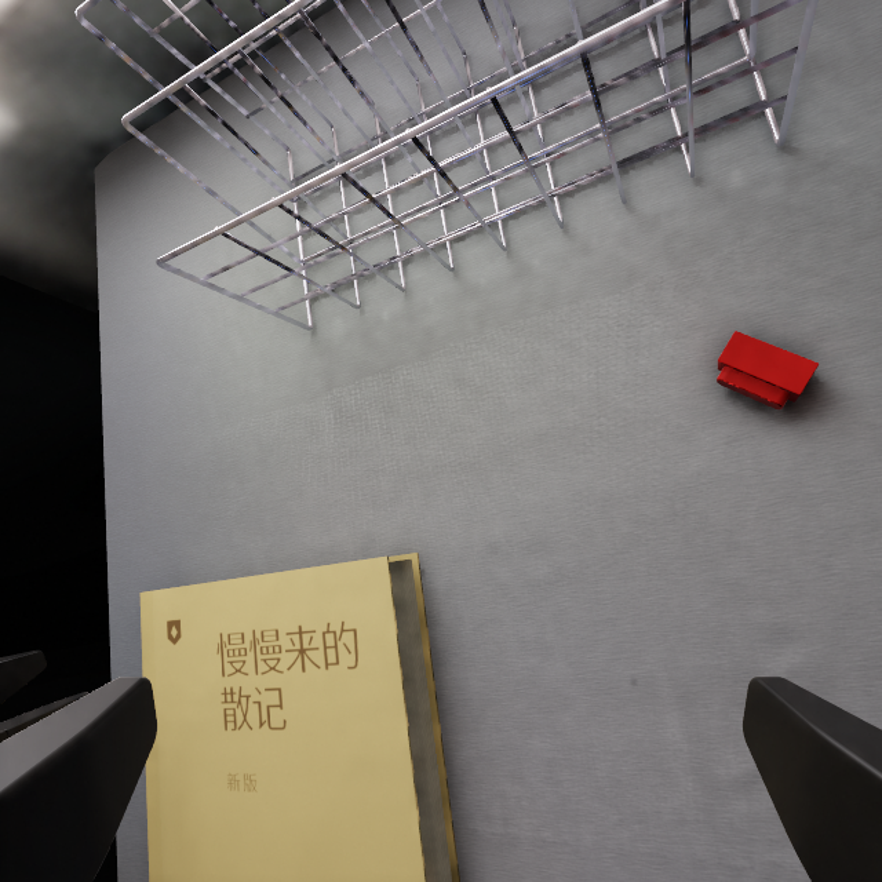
Operator: Is the wire rack at 583,47 left or right of the robot hand? Tell me briefly.
Robot: From what I can see, right.
Operator: Give me the in-plane correction for aiming the gripper at the red toy block at 773,386. Answer in a sentence.
Robot: Translate 123 millimeters right and 28 millimeters up.
Operator: The spot at pixel 860,215, left of the hand or right of it? Tell me briefly.
Robot: Should be right.
Operator: How far left/right must the TCP travel to sit in line with the spot at pixel 772,356? Tell me briefly.
Robot: Close to 122 millimeters right.
Operator: What left-right shift would put the TCP in line with the spot at pixel 214,571? Tell me briefly.
Robot: About 136 millimeters left, I think.
Operator: My hand camera: how far up or down to the wire rack at 583,47 from my aim? Tell me briefly.
Robot: Around 129 millimeters up, I think.
